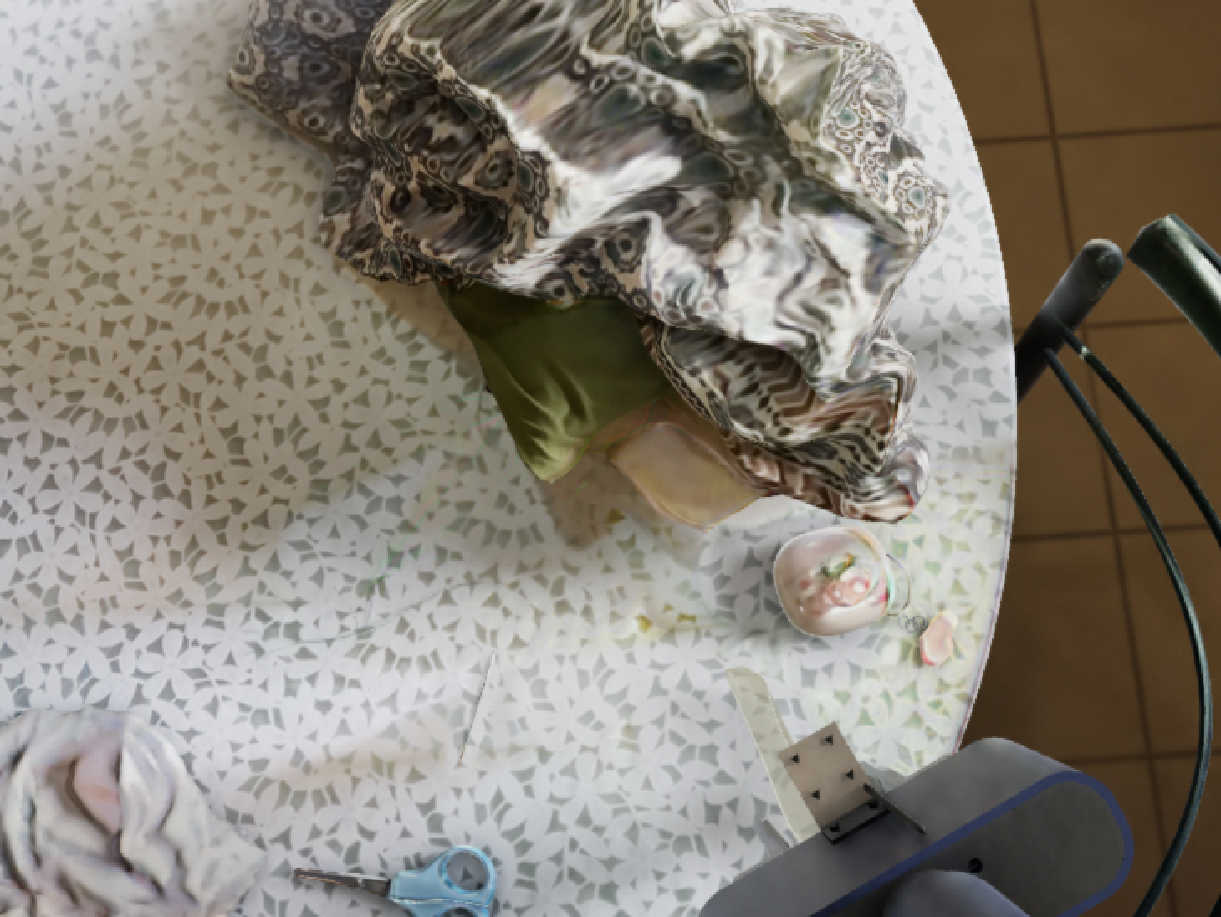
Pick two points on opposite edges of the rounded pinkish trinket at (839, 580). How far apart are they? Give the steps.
Real size ≈ 7.0 cm
Endpoints: (774, 584), (909, 576)
Size in pixels = √((909 - 774)² + (584 - 576)²) = 135 px
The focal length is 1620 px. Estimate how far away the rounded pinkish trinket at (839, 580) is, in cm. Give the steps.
Distance = focal length · real size / size in pixels = 1620 · 7.0 / 135 = 84.0 cm
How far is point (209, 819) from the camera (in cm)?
79.3
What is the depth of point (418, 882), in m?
0.78
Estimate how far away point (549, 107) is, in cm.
68.4
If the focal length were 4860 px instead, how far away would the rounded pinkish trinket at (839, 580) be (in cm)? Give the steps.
Distance = focal length · real size / size in pixels = 4860 · 7.0 / 135 = 252.0 cm
